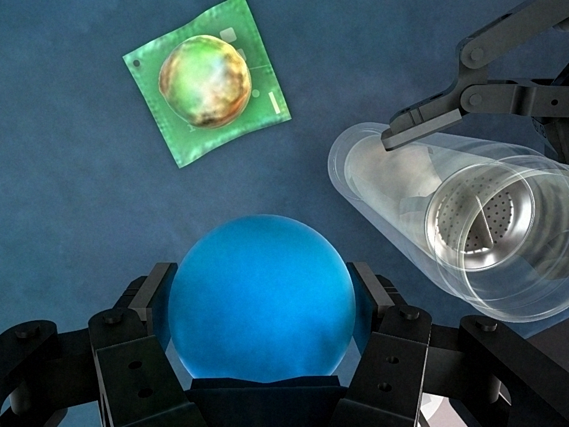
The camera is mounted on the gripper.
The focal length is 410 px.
Q: How far does the camera sit from the clear bottle @ column 441, row 194?
a) 7.4cm b) 14.5cm
A: b
Q: Compared with the blue ball @ column 238, row 274, is the spot at column 548, row 80 closer to the camera?
a) No b) Yes
A: a
Q: Depth reading at the spot at column 28, row 411?
a) 19.4cm b) 9.7cm
A: b
Q: Work out how far the spot at column 567, row 98 is from the blue ball @ column 238, row 274.
a) 8.1cm b) 15.5cm
A: b
Q: How far apart, point to point, are the spot at column 28, row 411 and the clear bottle @ column 441, row 194?
a) 13.8cm b) 7.9cm c) 24.1cm
A: a
